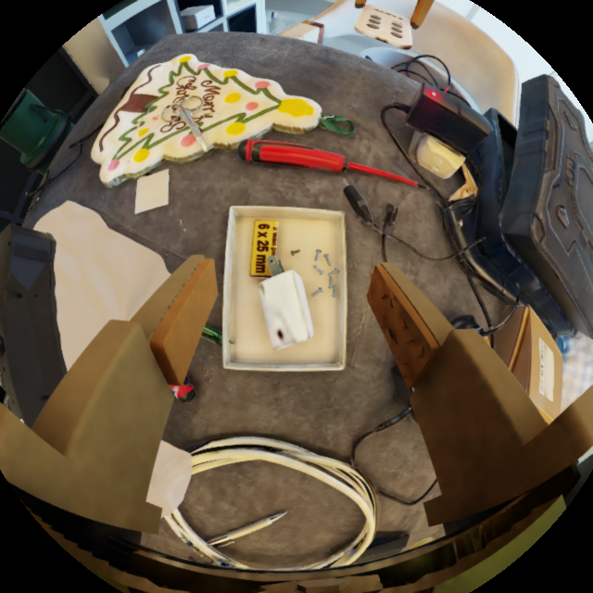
Input: Which way is the small white square sheet at (x=146, y=192), left or right of the gripper jaws?
Output: left
Input: Give the distance from the end effector fingertips to the red screwdriver at (x=332, y=159). (Unit: millimetres) Digits only.
Output: 142
Input: Determine how far the end effector tips are from the black power adapter at (x=437, y=110). (Unit: millimetres) Digits only.
Output: 185
Input: What's the horizontal offset of pixel (x=513, y=246) from the tool tip in this view in millimetres? Digits only. Positive means right.
Output: 189
